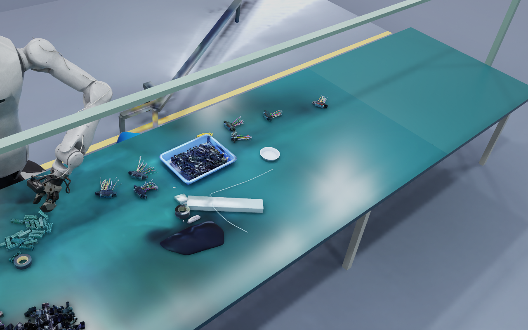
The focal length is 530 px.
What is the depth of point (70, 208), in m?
2.31
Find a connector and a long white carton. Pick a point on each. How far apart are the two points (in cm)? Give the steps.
Connector: at (137, 189), depth ≈ 240.5 cm
Long white carton: at (246, 206), depth ≈ 240.4 cm
Difference in the image plane ≈ 49.5 cm
Depth difference = 240.5 − 240.4 = 0.1 cm
Straight-line distance = √(difference in the image plane² + depth difference²) = √(49.5² + 0.1²) = 49.5 cm
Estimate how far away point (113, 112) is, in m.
1.63
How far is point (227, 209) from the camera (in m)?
2.39
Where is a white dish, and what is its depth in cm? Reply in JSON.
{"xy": [269, 155], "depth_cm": 274.6}
